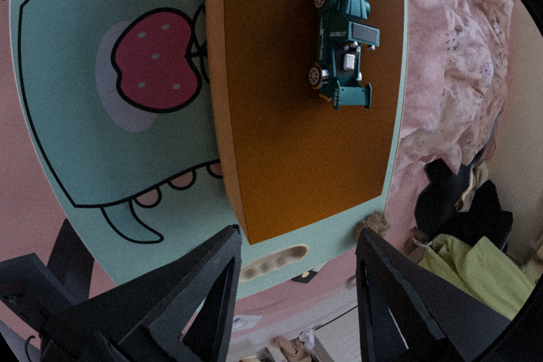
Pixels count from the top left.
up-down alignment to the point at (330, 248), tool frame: down: 19 cm
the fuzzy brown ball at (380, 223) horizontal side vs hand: right
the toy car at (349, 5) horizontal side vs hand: right
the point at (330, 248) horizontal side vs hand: right
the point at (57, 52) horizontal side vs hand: left
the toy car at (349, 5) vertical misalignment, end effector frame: up: 10 cm
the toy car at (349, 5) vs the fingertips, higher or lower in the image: higher
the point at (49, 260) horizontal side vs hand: left
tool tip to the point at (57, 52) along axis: 4 cm
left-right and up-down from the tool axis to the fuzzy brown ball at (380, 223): right: 12 cm, then down: 16 cm
